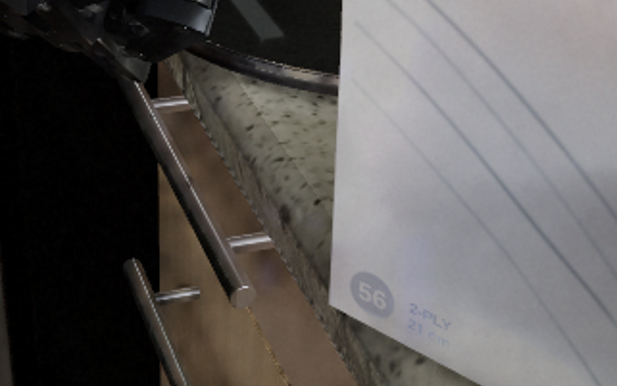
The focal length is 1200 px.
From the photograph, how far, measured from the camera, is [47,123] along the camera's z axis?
735mm

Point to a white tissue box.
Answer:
(567, 166)

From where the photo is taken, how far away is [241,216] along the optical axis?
615 mm

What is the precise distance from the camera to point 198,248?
2.326ft

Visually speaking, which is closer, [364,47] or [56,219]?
[364,47]

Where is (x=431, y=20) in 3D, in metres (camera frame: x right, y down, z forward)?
(0.031, -0.043, 0.300)

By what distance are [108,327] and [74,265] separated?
63mm

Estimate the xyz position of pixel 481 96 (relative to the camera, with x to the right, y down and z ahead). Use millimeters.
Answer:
(43, -24, 300)

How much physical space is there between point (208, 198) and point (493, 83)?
0.390 m

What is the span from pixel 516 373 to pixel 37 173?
1.572ft

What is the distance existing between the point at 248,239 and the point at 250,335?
10.2 cm

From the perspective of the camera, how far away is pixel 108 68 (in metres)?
0.460

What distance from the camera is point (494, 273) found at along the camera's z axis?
0.324m

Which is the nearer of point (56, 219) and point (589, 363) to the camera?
point (589, 363)

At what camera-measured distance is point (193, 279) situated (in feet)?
2.411

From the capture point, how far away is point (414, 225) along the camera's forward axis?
1.098 feet

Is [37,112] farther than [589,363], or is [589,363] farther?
[37,112]

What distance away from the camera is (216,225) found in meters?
0.550
